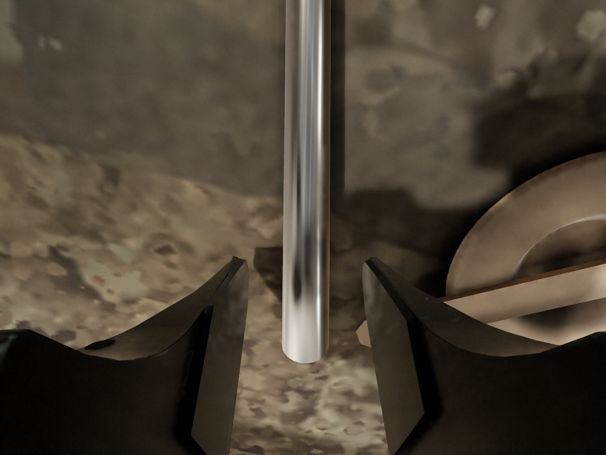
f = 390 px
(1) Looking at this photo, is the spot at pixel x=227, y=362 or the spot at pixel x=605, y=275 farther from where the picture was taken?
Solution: The spot at pixel x=605, y=275.
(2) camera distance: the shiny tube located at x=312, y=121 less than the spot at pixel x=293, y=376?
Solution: Yes.
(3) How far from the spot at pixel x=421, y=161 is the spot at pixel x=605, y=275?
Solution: 0.084m.
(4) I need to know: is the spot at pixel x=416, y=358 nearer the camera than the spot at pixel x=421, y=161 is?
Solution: Yes.
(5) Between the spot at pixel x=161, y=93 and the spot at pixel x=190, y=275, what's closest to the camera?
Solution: The spot at pixel x=161, y=93.
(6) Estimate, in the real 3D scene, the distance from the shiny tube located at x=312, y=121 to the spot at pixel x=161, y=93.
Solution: 0.050m.
